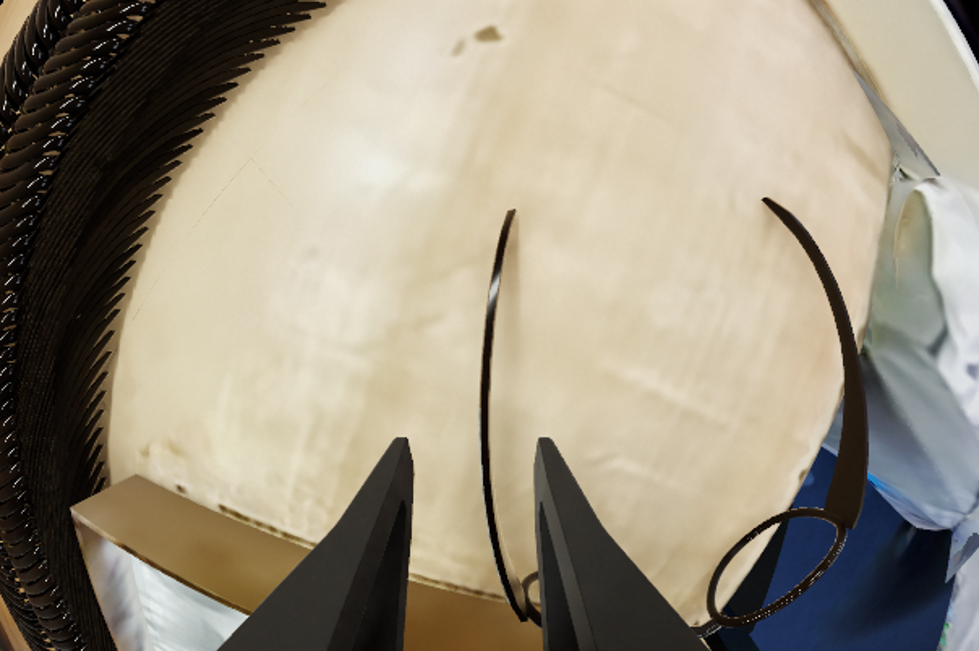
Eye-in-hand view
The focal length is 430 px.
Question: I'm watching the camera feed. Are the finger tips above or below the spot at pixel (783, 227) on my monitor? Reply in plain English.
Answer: In the frame, the finger tips are below the spot at pixel (783, 227).

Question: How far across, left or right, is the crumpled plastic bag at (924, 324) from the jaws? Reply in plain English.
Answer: I need to move sideways to line up with the crumpled plastic bag at (924, 324), and the move is 19.1cm right.

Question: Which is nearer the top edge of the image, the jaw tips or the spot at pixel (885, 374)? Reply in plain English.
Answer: The spot at pixel (885, 374) is closer to the top edge than the jaw tips.

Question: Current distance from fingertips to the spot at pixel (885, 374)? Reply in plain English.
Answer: The distance separating the spot at pixel (885, 374) from the fingertips is 20.3cm.

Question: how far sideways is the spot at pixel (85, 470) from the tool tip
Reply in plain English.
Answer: With respect to the gripper tips, the lateral displacement of the spot at pixel (85, 470) is 19.8cm left.

